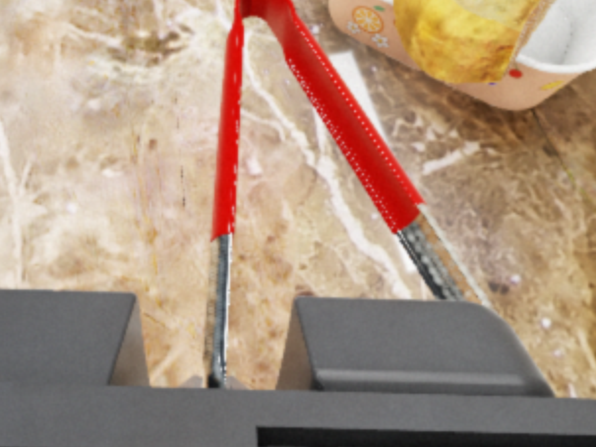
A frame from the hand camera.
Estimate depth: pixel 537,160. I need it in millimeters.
327 mm.
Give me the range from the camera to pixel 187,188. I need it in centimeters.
30 cm.
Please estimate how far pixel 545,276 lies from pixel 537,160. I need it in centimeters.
7 cm.
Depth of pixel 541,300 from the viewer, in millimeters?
300 mm.
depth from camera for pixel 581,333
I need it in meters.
0.30 m.
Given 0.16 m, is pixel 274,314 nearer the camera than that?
Nope.
